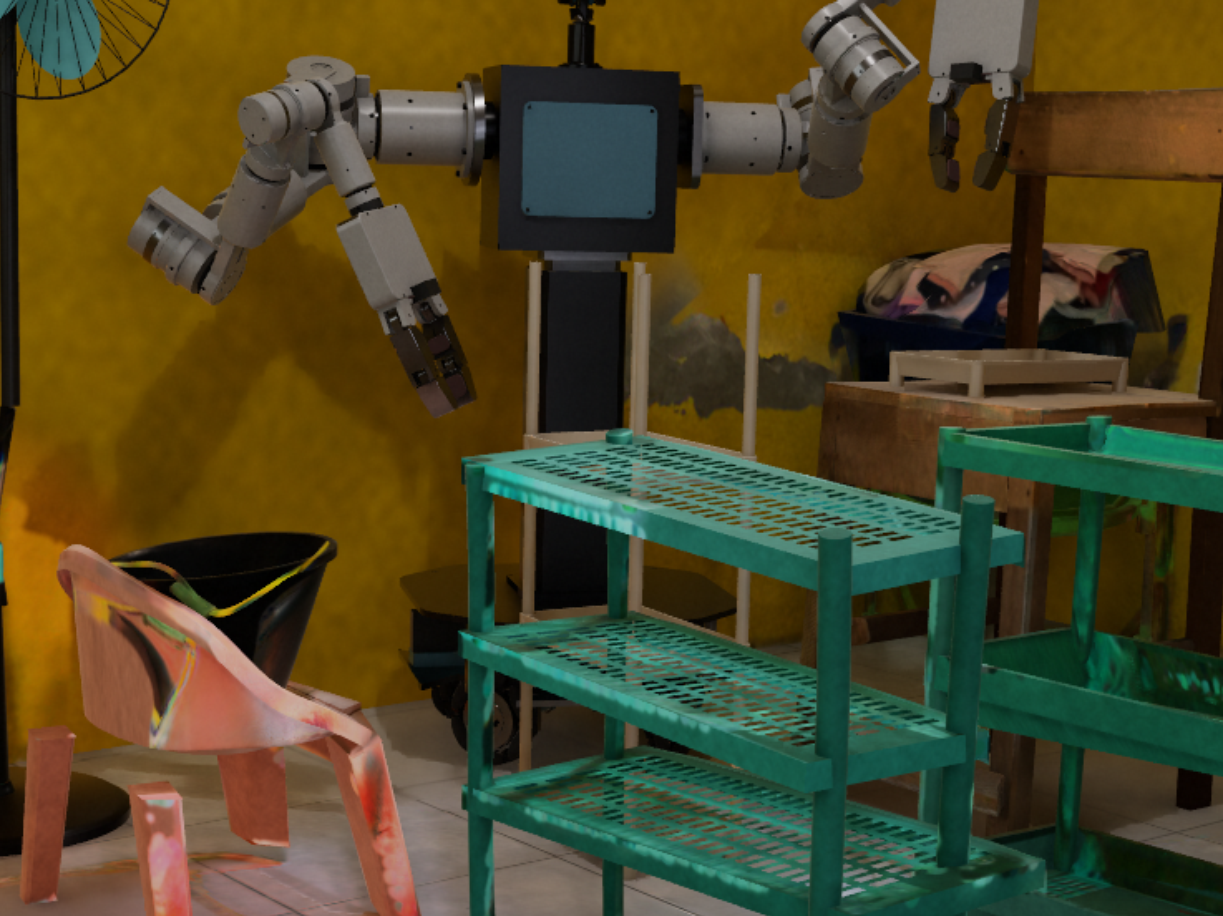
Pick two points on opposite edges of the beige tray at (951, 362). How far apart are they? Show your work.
Physical size: about 36.4 cm
Edges: (889, 374), (1128, 370)
Apparent size = sqrt((1128 - 889)^2 + (374 - 370)^2) = 239 px
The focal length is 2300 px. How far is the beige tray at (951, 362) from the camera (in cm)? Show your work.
Depth = focal length * physical size / apparent size = 2300 * 36.4 / 239 = 350.3 cm
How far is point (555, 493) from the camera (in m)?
2.268
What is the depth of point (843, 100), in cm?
345.6
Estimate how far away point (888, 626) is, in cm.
355.7
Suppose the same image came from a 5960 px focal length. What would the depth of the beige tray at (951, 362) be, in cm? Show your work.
Depth = focal length * physical size / apparent size = 5960 * 36.4 / 239 = 907.7 cm
